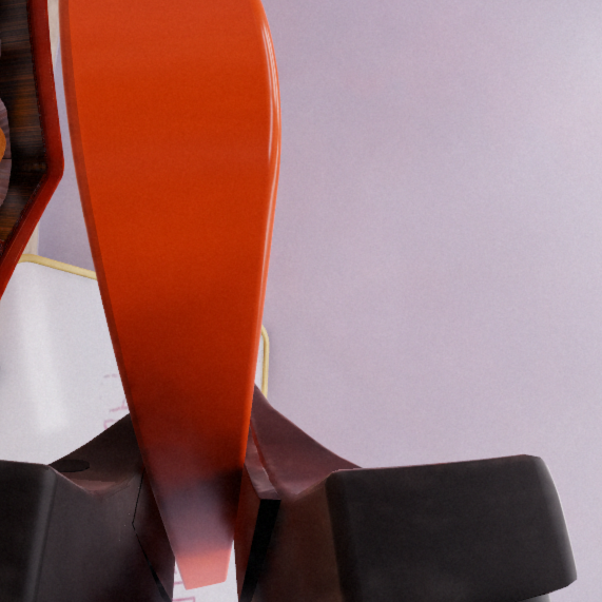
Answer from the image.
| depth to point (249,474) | 2.8 inches |
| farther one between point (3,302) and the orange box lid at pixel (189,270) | Point (3,302) |
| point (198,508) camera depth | 3.5 inches |
